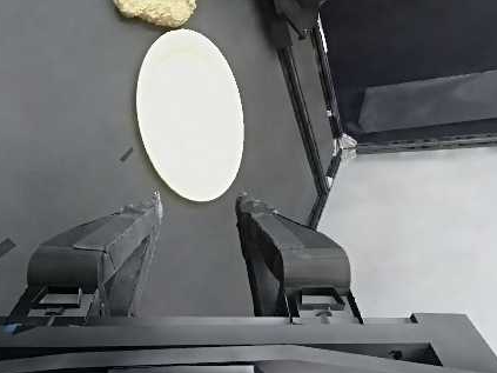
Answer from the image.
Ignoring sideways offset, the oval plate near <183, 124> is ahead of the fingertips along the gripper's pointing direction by 20.8 cm.
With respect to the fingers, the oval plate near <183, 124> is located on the left.
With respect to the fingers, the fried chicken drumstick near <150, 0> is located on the left.
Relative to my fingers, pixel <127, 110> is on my left.
